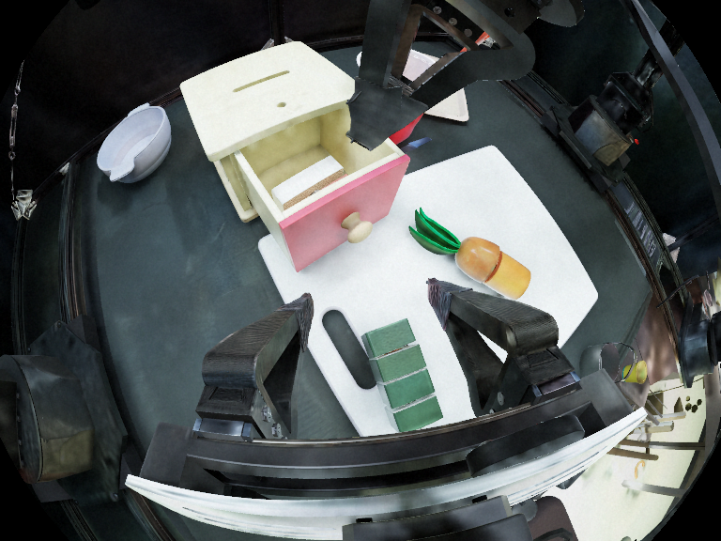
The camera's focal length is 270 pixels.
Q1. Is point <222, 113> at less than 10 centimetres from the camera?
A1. no

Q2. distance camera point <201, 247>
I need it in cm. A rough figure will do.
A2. 26

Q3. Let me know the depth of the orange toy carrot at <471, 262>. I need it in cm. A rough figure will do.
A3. 24

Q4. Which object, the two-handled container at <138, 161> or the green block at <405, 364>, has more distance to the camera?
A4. two-handled container

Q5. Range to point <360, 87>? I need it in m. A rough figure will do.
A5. 0.09

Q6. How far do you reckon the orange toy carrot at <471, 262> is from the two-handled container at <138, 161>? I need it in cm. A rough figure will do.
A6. 40

